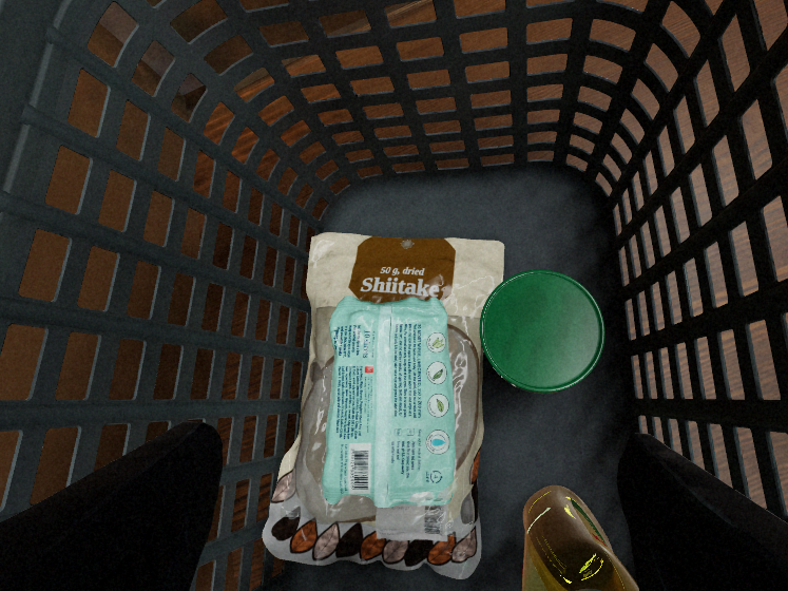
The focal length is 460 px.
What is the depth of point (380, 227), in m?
0.380
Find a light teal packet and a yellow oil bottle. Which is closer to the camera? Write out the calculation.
Light teal packet: at (399, 358), depth ≈ 28.9 cm
Yellow oil bottle: at (552, 534), depth ≈ 20.7 cm
Comparison: 20.7 < 28.9
Answer: yellow oil bottle
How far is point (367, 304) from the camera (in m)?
0.299
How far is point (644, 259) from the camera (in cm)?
27.0
